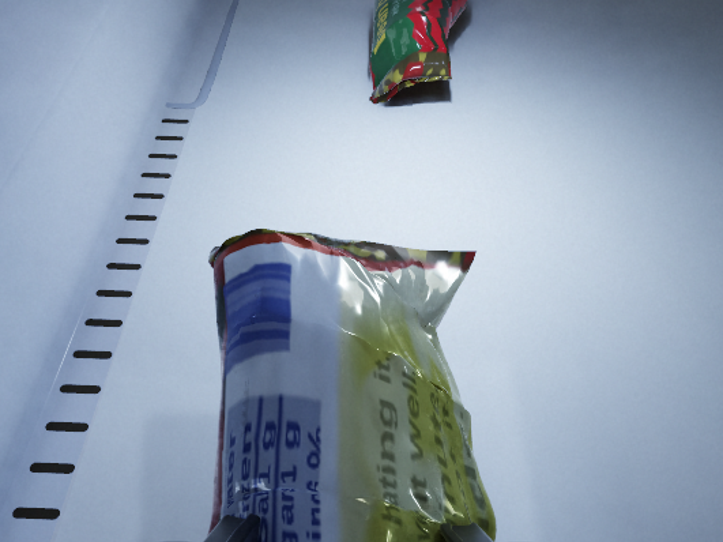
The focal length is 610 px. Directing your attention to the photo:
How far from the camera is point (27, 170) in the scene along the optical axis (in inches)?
8.80

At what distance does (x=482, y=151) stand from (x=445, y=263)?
0.205 m

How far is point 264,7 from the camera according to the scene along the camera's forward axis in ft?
1.499

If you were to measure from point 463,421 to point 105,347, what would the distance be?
0.601 ft

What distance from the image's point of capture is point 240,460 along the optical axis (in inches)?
4.51

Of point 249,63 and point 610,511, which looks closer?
point 610,511

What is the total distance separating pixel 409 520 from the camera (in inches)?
3.93

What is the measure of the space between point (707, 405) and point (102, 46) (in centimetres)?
30.8

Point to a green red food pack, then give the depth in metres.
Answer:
(428, 6), 0.362 metres

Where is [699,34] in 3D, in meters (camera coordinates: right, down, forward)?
(0.242, -0.169, 0.452)

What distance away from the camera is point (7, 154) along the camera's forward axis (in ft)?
0.701

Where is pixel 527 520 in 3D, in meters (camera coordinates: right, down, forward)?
(0.058, 0.087, 0.213)

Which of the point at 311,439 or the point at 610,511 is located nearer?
the point at 311,439

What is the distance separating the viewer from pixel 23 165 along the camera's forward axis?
0.221 meters

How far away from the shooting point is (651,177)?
0.342 m

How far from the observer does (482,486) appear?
0.369 feet

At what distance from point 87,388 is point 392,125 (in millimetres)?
223

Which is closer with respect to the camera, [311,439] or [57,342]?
[311,439]
